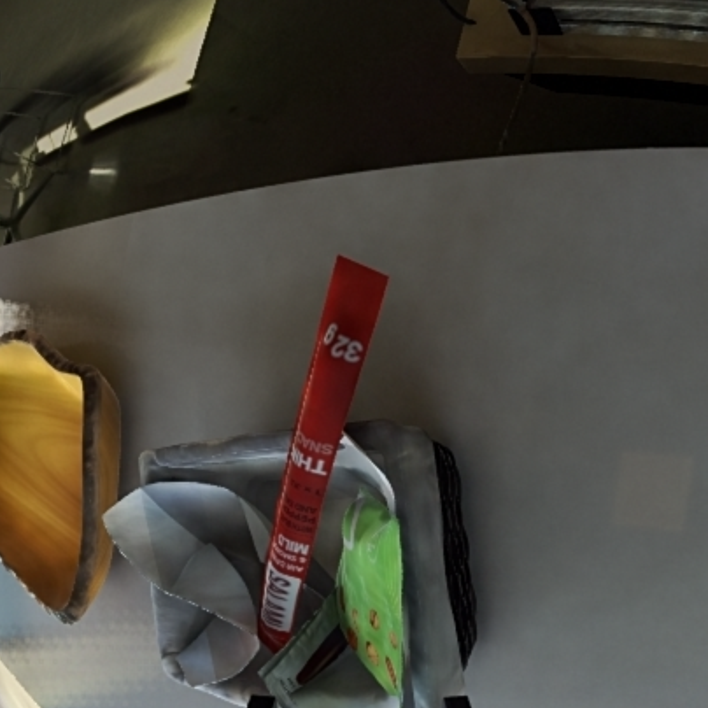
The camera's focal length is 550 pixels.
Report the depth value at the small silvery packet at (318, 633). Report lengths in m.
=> ~0.245 meters
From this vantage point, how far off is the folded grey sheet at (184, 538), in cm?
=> ~30.8 centimeters
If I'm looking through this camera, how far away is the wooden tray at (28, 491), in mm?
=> ~556 millimeters
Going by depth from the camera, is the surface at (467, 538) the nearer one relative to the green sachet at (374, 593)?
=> No
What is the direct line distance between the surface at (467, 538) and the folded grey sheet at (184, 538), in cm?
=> ~16.6 centimeters
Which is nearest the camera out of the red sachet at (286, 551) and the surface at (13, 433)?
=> The red sachet at (286, 551)
